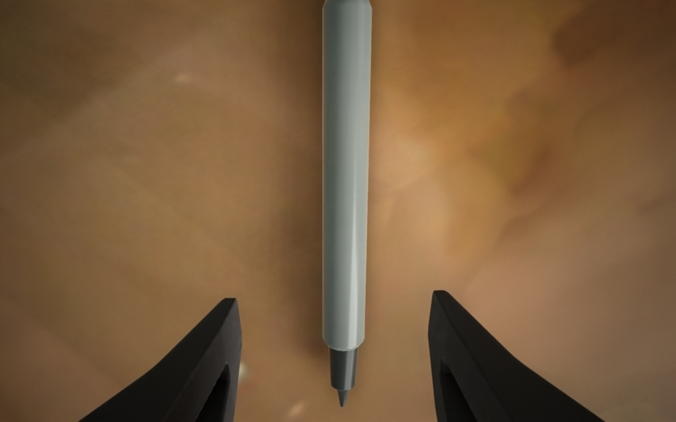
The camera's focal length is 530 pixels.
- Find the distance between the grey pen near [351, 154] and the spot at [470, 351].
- 7.3 centimeters
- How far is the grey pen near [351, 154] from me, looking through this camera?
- 14.9 centimeters
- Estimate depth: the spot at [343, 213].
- 15.3 centimeters
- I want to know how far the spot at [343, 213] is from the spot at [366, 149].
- 1.9 centimeters
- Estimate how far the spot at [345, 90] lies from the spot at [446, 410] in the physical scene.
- 8.4 centimeters
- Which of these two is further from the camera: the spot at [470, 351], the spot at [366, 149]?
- The spot at [366, 149]
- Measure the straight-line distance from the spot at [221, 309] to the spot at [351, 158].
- 5.8 centimeters
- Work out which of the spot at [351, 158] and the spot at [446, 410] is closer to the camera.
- The spot at [446, 410]
